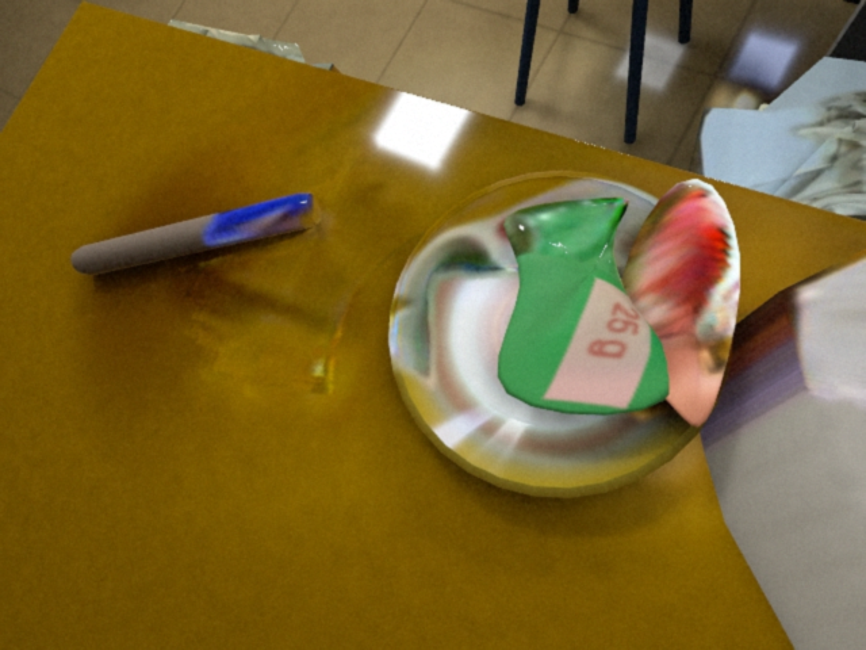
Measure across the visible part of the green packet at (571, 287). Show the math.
True size: about 9.5 cm
Edge pixels: (560, 202), (588, 414)
Size in the image = sqrt((588 - 560)^2 + (414 - 202)^2) = 214 px
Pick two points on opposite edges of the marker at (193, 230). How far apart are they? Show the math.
True size: about 1.9 cm
Edge pixels: (191, 219), (199, 251)
Size in the image = sqrt((199 - 191)^2 + (251 - 219)^2) = 33 px
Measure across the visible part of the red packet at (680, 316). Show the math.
True size: about 9.7 cm
Edge pixels: (680, 183), (680, 414)
Size in the image = 414 - 183 = 231 px
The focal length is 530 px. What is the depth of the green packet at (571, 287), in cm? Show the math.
Distance from the camera = focal length * true size / size in the image = 530 * 9.5 / 214 = 23.5 cm
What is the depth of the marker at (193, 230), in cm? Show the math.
Distance from the camera = focal length * true size / size in the image = 530 * 1.9 / 33 = 30.5 cm
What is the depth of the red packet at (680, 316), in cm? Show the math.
Distance from the camera = focal length * true size / size in the image = 530 * 9.7 / 231 = 22.3 cm
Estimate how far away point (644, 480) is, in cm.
24.3
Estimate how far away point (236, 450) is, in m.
0.294
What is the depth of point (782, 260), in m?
0.252
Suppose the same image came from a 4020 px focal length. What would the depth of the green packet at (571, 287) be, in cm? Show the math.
Distance from the camera = focal length * true size / size in the image = 4020 * 9.5 / 214 = 178.5 cm
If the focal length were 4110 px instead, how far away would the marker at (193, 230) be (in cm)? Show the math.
Distance from the camera = focal length * true size / size in the image = 4110 * 1.9 / 33 = 236.6 cm
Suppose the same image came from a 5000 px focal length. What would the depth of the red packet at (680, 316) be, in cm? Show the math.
Distance from the camera = focal length * true size / size in the image = 5000 * 9.7 / 231 = 210.0 cm
